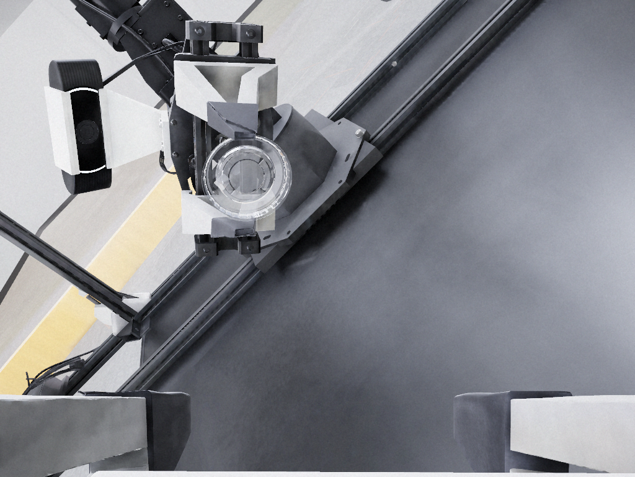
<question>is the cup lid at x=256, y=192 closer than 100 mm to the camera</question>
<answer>no</answer>
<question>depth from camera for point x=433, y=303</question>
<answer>391 mm</answer>
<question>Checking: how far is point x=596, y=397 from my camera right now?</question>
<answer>81 mm</answer>
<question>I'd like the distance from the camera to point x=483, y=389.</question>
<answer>315 mm</answer>
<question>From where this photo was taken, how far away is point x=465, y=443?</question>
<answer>116 mm</answer>
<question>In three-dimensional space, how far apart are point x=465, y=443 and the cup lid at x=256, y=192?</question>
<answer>192 mm</answer>
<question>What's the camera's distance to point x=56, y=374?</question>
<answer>759 mm</answer>
